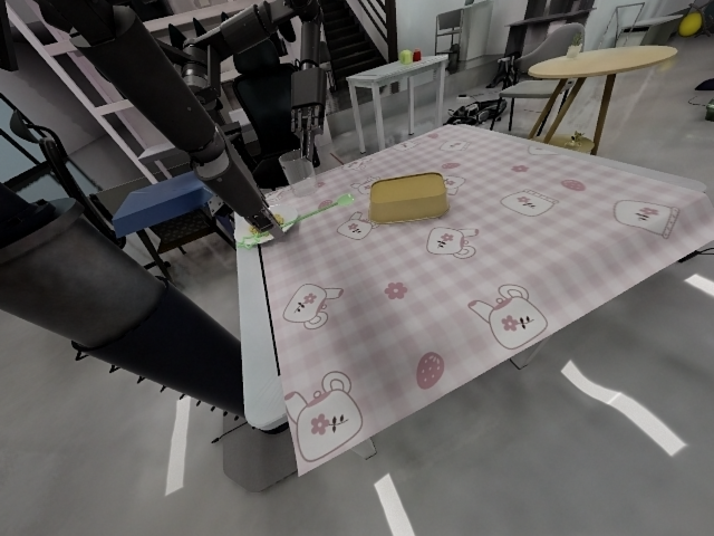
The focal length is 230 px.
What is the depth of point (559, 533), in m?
0.647
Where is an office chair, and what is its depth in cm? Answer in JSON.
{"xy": [46, 143], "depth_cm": 110.5}
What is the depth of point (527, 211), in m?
0.425
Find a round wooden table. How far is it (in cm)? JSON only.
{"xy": [553, 70], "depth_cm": 129.1}
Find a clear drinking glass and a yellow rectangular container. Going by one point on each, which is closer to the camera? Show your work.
Clear drinking glass: pixel (291, 165), depth ≈ 57.3 cm
Yellow rectangular container: pixel (399, 201), depth ≈ 44.7 cm
Comparison: 44.7 < 57.3
Closer: yellow rectangular container
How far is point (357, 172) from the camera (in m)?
0.681
